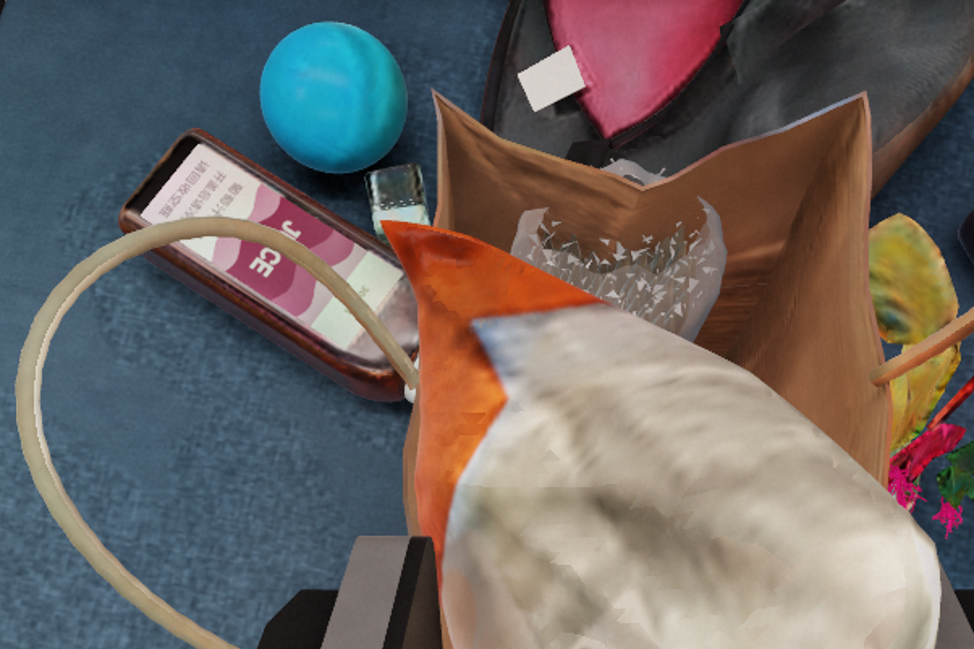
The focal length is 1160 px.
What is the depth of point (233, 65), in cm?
54.6
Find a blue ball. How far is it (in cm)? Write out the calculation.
Position in the image: (335, 72)
Edge pixels: (334, 22), (334, 173)
Size in pixels = 173 - 22 = 151 px
Physical size ≈ 6.2 cm
Depth = focal length · physical size / size in pixels = 1160 · 6.2 / 151 = 47.6 cm
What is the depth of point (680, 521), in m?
0.086
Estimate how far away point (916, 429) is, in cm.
39.6
